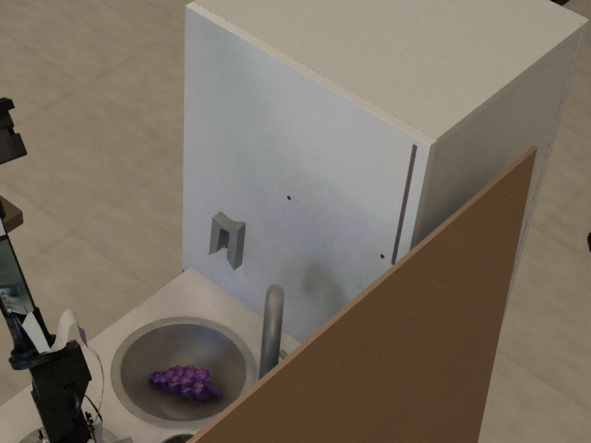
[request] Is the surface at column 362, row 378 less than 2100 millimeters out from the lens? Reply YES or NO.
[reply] YES
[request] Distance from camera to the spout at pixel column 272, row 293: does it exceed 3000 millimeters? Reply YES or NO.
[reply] NO
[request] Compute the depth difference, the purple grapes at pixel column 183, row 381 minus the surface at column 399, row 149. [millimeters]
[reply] about 249 millimeters
